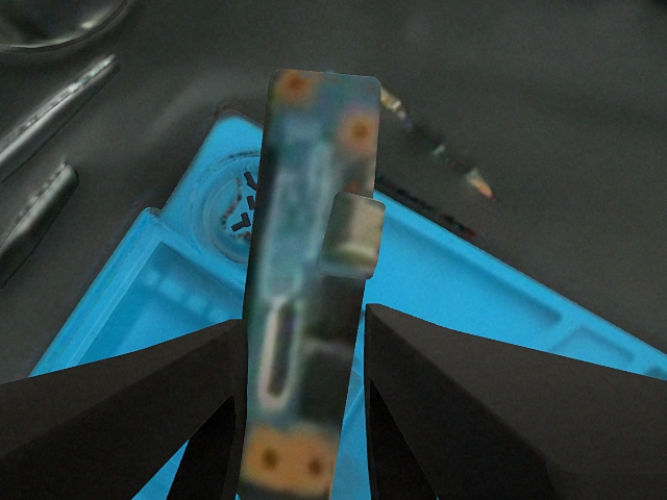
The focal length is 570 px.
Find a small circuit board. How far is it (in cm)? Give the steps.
Position in the image: (319, 320)
Edge pixels: (245, 281), (363, 294)
Apparent size = √((363 - 245)² + (294 - 281)²) = 119 px
Actual size ≈ 2.1 cm
Distance = focal length × actual size / apparent size = 570 × 2.1 / 119 = 10.1 cm
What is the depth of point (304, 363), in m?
0.098
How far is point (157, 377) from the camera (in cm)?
5.3
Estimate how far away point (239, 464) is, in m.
0.089
